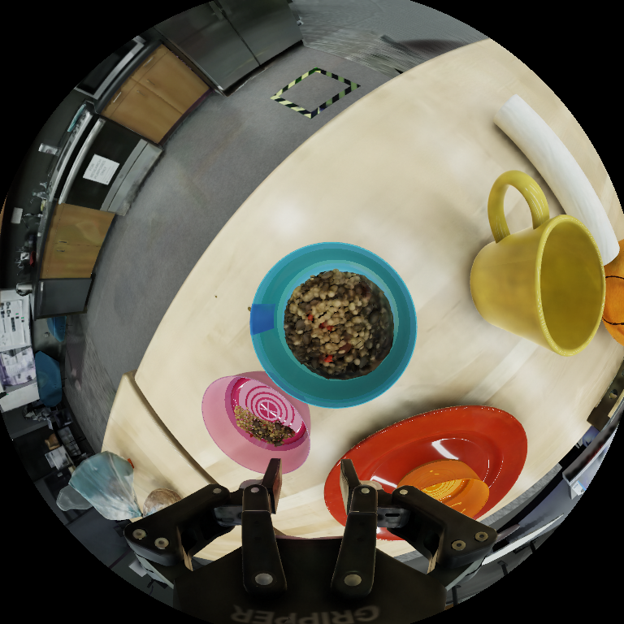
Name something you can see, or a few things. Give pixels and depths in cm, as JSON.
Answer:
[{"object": "blue bowl", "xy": [305, 266], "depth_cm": 18.1}, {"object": "pink bowl", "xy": [228, 432], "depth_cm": 22.4}, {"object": "yellow mug", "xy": [545, 286], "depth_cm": 12.4}]

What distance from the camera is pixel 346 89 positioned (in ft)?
3.278

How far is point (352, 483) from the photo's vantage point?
94 millimetres

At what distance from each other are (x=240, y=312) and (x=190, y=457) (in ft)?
1.021

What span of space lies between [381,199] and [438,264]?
78 millimetres

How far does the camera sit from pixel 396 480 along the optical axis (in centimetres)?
20.3

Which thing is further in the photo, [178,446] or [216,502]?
[178,446]

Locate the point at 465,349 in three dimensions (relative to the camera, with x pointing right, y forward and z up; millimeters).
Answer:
(147, 178, -36)

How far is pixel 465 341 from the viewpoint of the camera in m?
0.177

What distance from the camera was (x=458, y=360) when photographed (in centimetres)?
18.1

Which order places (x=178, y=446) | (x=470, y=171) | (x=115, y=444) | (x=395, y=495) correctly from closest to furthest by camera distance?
1. (x=395, y=495)
2. (x=470, y=171)
3. (x=178, y=446)
4. (x=115, y=444)

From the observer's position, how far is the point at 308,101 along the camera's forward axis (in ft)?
3.517

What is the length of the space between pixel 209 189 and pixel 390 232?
1.568m

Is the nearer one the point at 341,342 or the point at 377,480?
the point at 341,342

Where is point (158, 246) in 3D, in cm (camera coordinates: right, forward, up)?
(-122.5, 145.1, 52.1)

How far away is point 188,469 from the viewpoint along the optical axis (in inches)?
11.71

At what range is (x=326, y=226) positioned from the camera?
0.198 meters

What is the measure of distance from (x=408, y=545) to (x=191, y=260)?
5.615 ft
